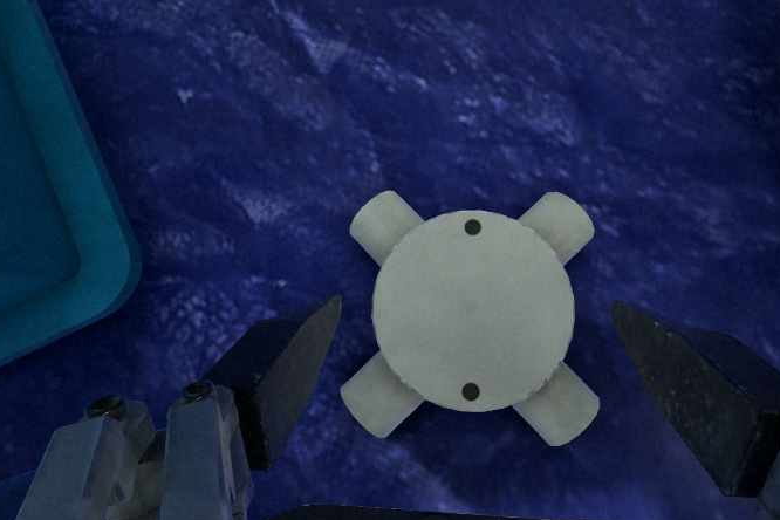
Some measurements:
gripper pushed 6 centimeters where it points... still short of the surface at x=36, y=98? -> No
quick check: the surface at x=36, y=98 left or right of the tool tip
Reply in plain English. -> For the surface at x=36, y=98, it's left.
Sideways distance, fingertips to the surface at x=33, y=98? Reply in plain English. -> I'd say 16.8 centimeters left.
Distance from the jaw tips to the surface at x=33, y=98 along the approach axis? Reply in plain English. -> About 3.1 centimeters, forward only.
What's the gripper-frame vertical offset between the gripper's line and the surface at x=33, y=98? Reply in plain English. -> Should be 6.3 centimeters up.
